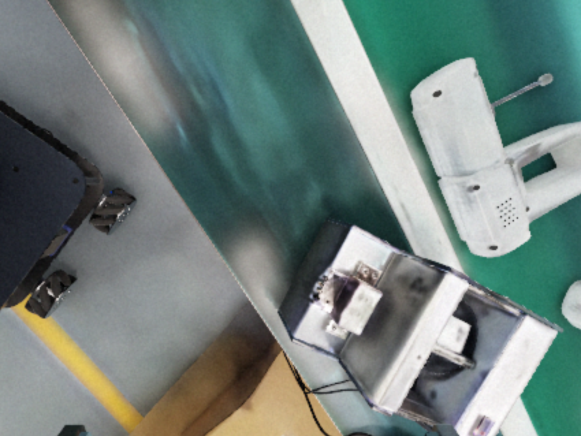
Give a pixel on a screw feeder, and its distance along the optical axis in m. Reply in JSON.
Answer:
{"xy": [473, 351], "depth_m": 0.276}

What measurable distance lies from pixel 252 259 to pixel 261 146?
0.125 metres

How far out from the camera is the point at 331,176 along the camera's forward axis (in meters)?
0.358

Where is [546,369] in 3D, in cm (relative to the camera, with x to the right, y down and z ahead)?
(39.1, 23.5, 49.0)

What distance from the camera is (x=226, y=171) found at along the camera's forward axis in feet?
1.066

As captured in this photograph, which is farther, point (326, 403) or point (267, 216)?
point (326, 403)

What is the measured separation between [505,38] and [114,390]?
4.514ft

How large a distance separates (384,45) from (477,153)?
0.509ft

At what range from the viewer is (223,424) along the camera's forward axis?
701 mm

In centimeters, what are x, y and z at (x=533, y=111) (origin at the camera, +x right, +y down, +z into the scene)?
(30.7, -13.4, 42.2)

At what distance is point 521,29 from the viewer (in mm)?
402

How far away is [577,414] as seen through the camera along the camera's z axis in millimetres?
523

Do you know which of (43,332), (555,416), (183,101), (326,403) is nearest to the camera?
(183,101)

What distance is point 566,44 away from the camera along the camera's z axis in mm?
422

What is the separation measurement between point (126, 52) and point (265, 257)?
0.247 meters

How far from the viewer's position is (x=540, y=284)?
46.4 centimetres

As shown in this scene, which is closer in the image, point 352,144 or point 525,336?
point 525,336

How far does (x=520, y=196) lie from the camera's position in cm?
37.2
